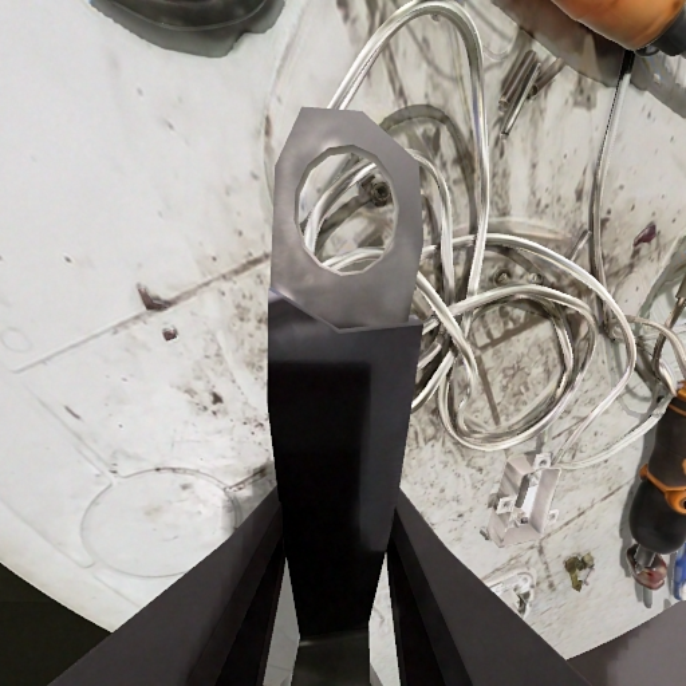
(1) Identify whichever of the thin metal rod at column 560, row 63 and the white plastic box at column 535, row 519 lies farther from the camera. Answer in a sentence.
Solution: In terms of distance to the camera, between the thin metal rod at column 560, row 63 and the white plastic box at column 535, row 519 the larger belongs to the white plastic box.
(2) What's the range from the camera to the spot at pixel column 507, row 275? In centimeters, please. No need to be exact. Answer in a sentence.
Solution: The distance between the lens and the spot at pixel column 507, row 275 is 19 cm.
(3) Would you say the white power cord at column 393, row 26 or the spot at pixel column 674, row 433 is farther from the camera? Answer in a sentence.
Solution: Of the white power cord at column 393, row 26 and the spot at pixel column 674, row 433, the more remote from the camera is the spot at pixel column 674, row 433.
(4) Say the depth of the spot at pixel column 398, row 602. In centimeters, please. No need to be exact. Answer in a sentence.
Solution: In this image, the depth of the spot at pixel column 398, row 602 is roughly 8 cm.
